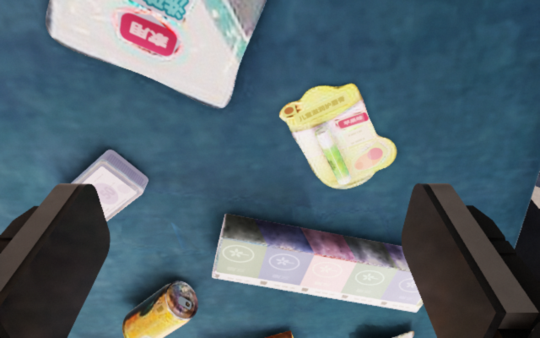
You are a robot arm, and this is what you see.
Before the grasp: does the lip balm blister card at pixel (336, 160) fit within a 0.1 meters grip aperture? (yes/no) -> yes
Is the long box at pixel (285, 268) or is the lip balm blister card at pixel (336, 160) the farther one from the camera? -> the long box
